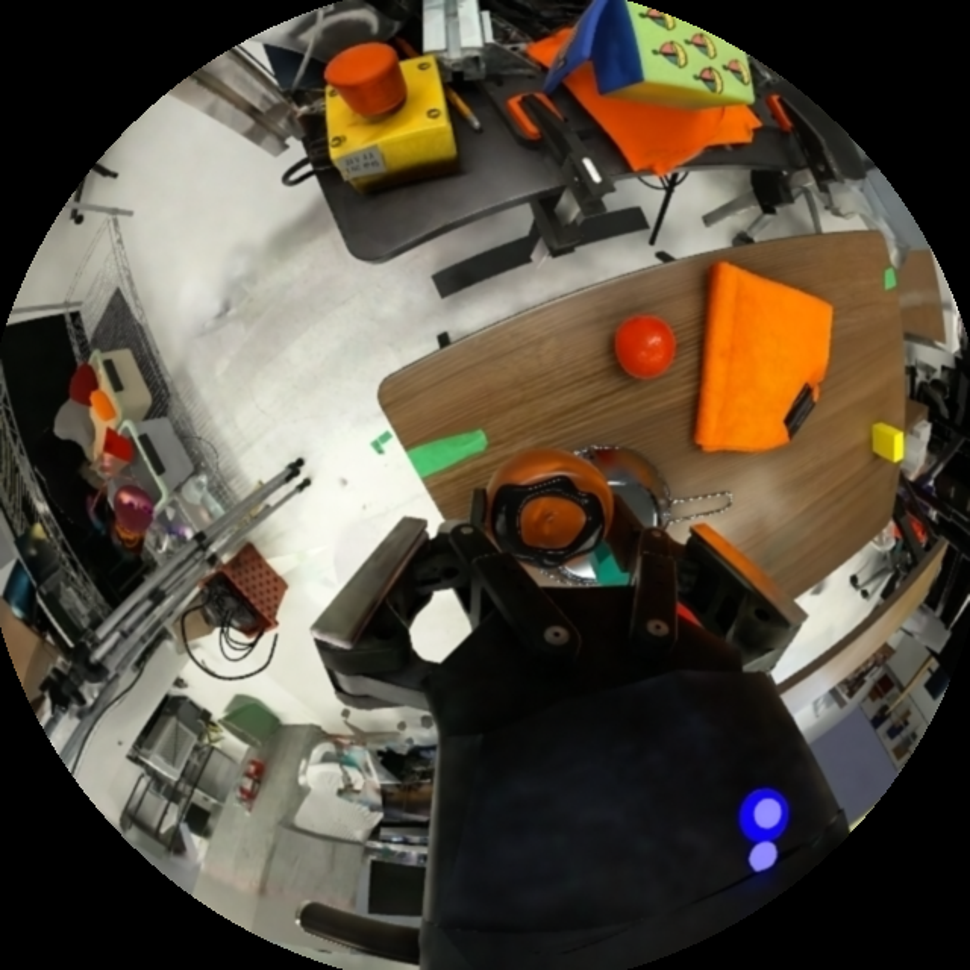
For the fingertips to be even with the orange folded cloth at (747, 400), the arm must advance 7 centimeters.
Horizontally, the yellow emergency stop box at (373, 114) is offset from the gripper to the left.
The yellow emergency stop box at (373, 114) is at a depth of 11 centimeters.
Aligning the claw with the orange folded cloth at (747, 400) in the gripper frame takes 18 centimeters to the right and 5 centimeters up.
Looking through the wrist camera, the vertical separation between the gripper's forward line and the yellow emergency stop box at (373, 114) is 22 centimeters up.
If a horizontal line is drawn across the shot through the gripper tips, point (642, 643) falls below it.
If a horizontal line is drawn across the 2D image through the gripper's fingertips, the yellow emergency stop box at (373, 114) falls above it.
